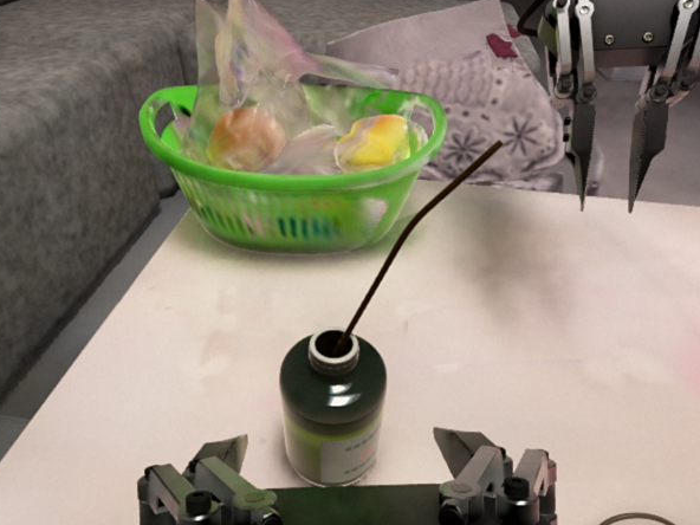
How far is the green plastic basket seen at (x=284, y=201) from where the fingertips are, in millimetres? I estimate 226 millimetres.
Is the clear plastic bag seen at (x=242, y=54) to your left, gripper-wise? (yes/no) Yes
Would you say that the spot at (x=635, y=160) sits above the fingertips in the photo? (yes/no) Yes.
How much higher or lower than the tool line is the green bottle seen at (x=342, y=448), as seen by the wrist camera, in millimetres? About 15 millimetres down.
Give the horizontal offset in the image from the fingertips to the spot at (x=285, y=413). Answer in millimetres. Looks like 29 millimetres to the left.
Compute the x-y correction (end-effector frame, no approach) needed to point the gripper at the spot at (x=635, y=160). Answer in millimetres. Translate 177 millimetres to the right and 147 millimetres up.
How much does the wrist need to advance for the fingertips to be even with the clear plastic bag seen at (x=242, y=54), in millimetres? Around 84 millimetres forward.
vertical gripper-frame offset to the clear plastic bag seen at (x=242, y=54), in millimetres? Moving 224 millimetres up aligns it.
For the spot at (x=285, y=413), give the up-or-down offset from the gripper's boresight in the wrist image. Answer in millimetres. 3 millimetres up in the tool frame.
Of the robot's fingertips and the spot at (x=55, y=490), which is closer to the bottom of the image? The spot at (x=55, y=490) is closer to the bottom edge than the robot's fingertips.
